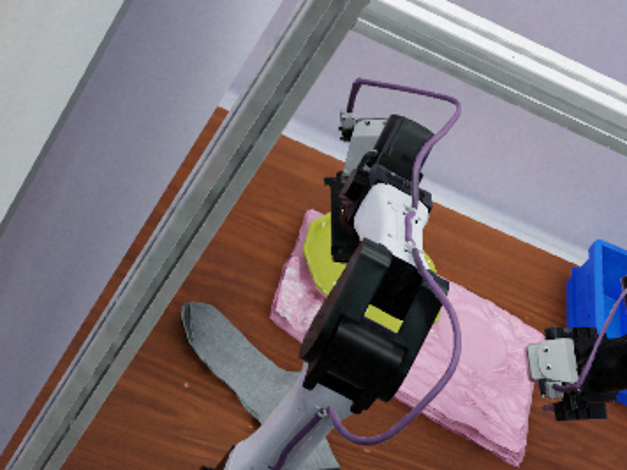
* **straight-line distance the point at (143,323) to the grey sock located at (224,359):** 0.92 m
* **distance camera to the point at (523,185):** 2.71 m
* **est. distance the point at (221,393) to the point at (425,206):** 0.41 m
